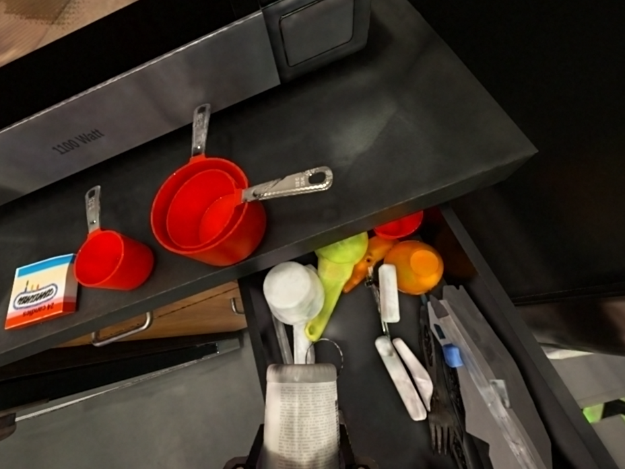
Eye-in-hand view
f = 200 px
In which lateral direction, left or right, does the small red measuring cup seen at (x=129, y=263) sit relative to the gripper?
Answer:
left
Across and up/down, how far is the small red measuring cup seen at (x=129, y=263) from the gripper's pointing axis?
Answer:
left 16.0 centimetres, up 13.2 centimetres
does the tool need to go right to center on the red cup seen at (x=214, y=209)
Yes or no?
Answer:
no
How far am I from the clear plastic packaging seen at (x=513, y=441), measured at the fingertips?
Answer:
around 21.2 centimetres
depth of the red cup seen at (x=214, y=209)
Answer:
around 21.1 centimetres
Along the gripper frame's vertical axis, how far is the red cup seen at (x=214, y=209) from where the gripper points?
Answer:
up 19.1 centimetres
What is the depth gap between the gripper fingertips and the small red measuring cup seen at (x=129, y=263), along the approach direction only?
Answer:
around 1.9 centimetres
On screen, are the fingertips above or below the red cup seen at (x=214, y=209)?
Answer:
below
